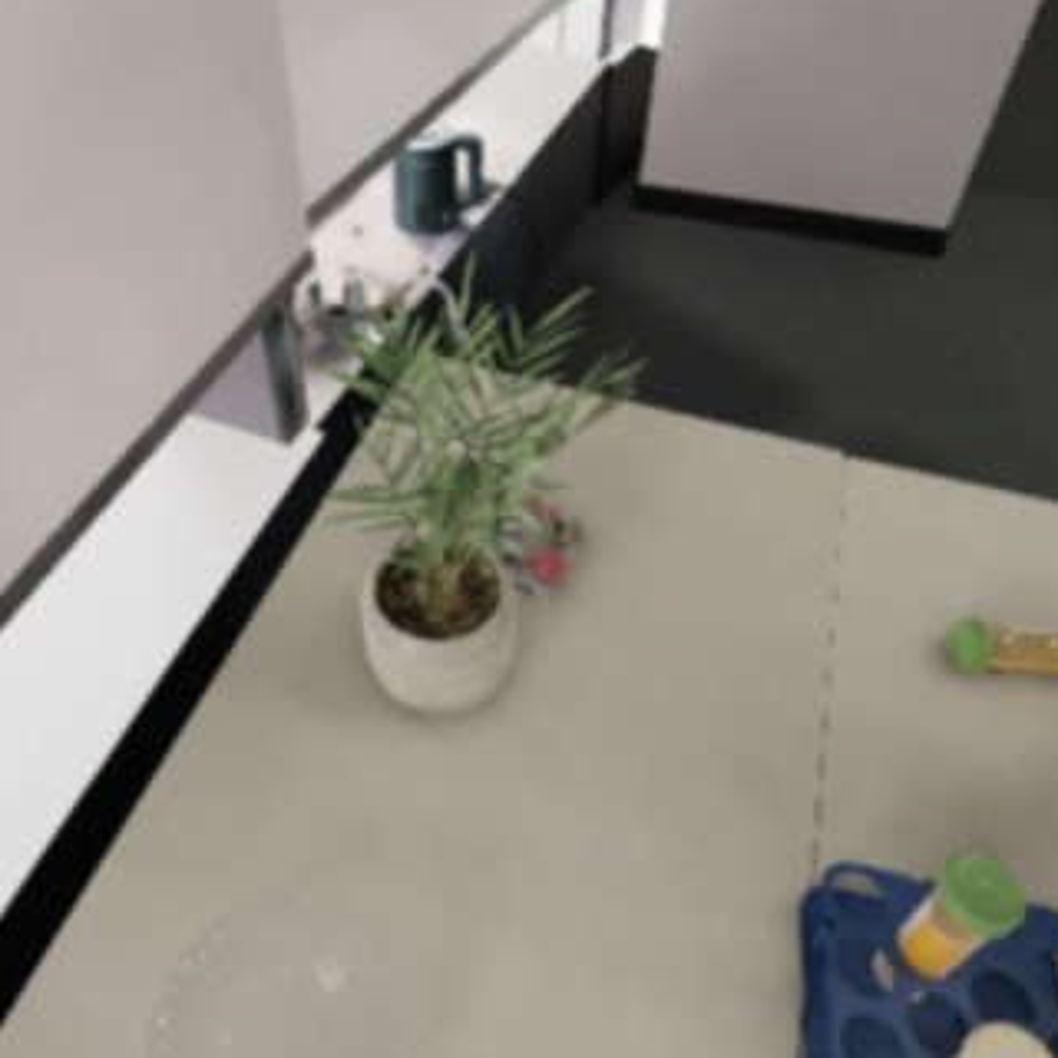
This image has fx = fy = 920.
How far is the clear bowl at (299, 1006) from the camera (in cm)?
45.5
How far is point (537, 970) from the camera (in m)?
0.514
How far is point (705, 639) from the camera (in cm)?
66.7
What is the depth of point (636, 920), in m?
0.531
